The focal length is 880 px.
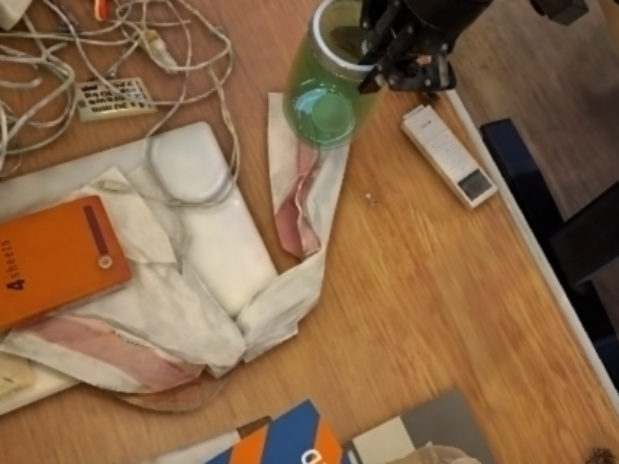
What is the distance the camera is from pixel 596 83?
203.2cm

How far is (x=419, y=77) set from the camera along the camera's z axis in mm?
712

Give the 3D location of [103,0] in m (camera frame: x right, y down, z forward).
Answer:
(-0.228, -0.257, 0.987)

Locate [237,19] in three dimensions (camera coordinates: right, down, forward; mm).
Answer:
(-84, -248, 1025)

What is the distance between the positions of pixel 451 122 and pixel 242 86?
251mm

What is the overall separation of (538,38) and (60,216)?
58.25 inches

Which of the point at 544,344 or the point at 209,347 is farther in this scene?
the point at 544,344

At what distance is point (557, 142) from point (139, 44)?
1.229 metres

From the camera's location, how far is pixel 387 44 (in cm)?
76.5

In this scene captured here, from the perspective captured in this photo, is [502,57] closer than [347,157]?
No

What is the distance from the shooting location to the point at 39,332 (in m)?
0.824

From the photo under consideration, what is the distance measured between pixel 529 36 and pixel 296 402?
142.1 centimetres

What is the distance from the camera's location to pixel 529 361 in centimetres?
95.0

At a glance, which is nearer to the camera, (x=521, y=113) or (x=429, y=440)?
(x=429, y=440)

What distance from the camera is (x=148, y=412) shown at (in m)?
0.852

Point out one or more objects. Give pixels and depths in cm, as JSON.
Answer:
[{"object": "white cloth", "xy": [161, 380], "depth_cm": 83.3}, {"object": "orange box", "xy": [0, 286], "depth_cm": 83.1}, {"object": "white remote control", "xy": [419, 119], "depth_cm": 101.1}, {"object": "silver laptop", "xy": [206, 174], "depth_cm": 93.4}]

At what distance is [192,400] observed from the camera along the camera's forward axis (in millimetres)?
856

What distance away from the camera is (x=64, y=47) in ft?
3.174
